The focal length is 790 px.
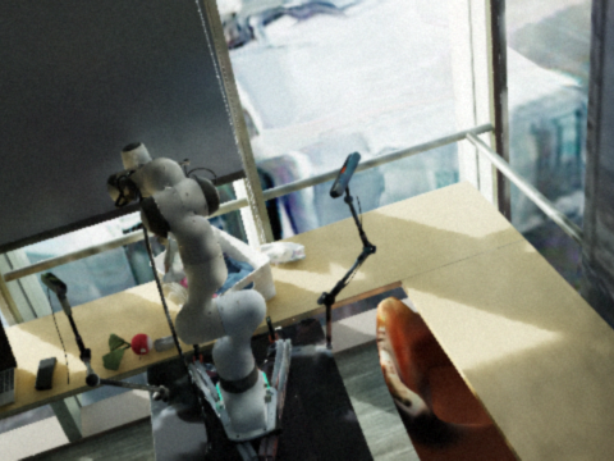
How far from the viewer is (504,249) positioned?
2.87 m

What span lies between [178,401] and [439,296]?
0.94 metres

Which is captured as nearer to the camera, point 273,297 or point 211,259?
point 211,259

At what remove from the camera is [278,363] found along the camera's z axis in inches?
98.62

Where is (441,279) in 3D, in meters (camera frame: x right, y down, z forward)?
(0.471, 0.172, 2.795)

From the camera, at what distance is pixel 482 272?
9.158 ft

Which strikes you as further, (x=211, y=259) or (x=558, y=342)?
(x=558, y=342)

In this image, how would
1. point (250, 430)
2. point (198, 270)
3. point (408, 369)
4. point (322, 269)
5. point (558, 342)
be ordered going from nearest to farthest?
point (198, 270)
point (250, 430)
point (558, 342)
point (408, 369)
point (322, 269)

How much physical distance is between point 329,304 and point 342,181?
0.39 meters

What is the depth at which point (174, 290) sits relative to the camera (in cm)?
283.8

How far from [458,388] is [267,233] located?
0.95m

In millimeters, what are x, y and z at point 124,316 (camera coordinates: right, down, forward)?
(-676, 320, 2924)

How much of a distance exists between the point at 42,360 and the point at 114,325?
0.28 m

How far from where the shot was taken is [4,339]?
2.77m

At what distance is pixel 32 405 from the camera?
264.0 cm

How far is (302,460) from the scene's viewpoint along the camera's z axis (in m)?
2.24

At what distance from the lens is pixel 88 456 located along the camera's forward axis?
339.5cm
